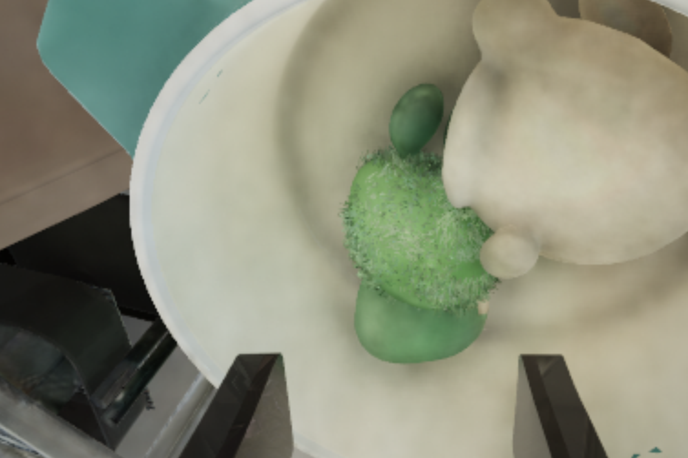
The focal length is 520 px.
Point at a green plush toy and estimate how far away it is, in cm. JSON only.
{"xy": [393, 243], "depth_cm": 12.3}
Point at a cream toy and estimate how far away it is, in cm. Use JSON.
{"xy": [548, 123], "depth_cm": 9.8}
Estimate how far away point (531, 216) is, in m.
0.111
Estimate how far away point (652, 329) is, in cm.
14.4
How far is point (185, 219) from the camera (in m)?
0.105
